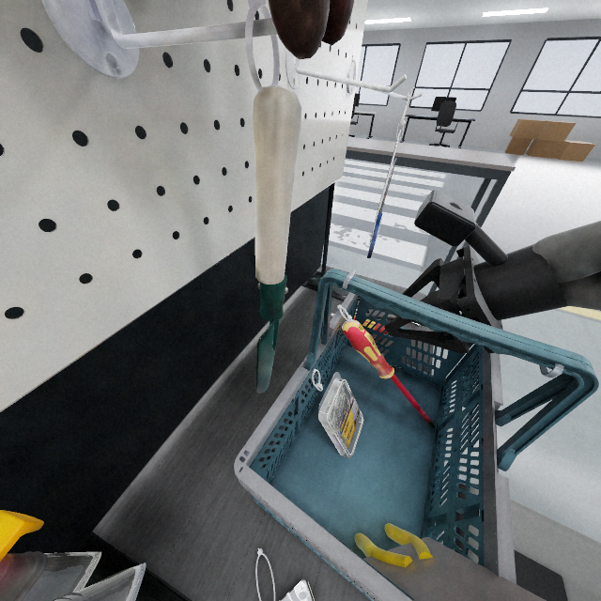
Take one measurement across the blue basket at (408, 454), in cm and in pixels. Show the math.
Real size ≈ 19.0 cm
Edges: (350, 582), (461, 316)
Apparent size = √((461 - 350)² + (582 - 316)²) = 288 px
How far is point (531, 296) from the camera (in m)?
0.185
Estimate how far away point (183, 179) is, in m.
0.152
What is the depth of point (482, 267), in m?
0.212
